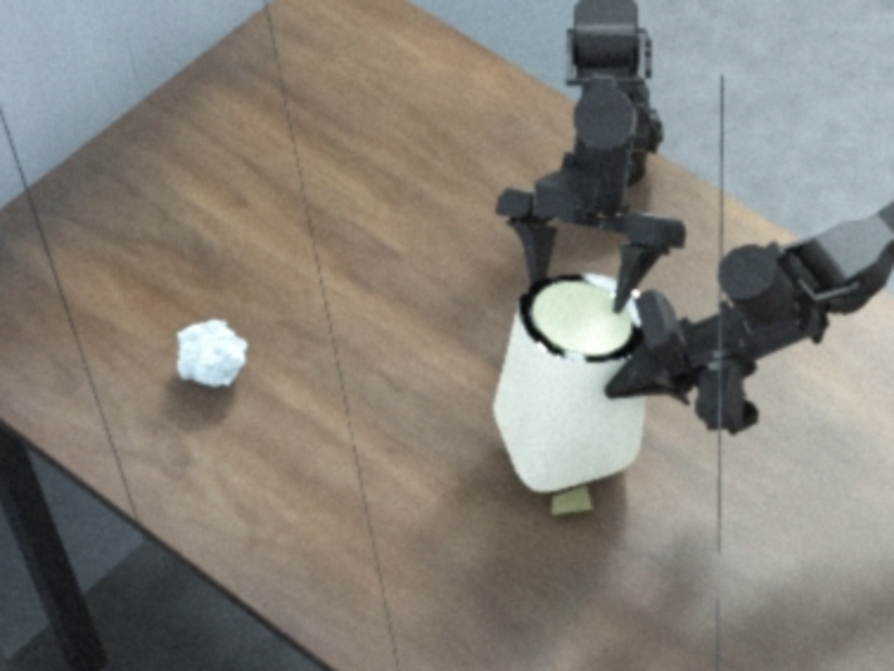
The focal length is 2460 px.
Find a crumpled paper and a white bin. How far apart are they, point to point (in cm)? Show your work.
Crumpled paper: pixel (205, 342), depth ≈ 257.1 cm
White bin: pixel (598, 435), depth ≈ 244.9 cm
Offset in the image plane ≈ 42.8 cm
Depth offset = 257.1 − 244.9 = 12.2 cm
Distance = √(offset in the image plane² + depth offset²) = √(42.8² + 12.2²) = 44.5 cm
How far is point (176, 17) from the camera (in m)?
2.84
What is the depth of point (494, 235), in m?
2.74
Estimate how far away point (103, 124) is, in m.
2.84
